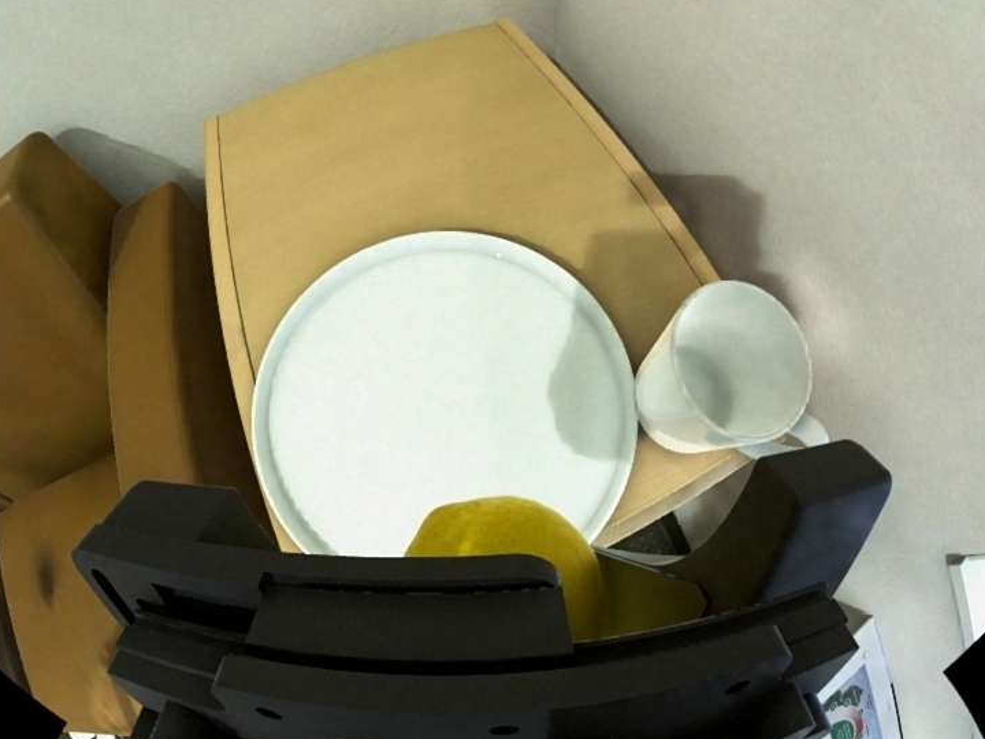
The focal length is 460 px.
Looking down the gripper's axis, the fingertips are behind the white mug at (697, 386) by 16cm.
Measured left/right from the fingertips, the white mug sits 15cm to the right.
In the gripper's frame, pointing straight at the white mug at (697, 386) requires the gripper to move down.
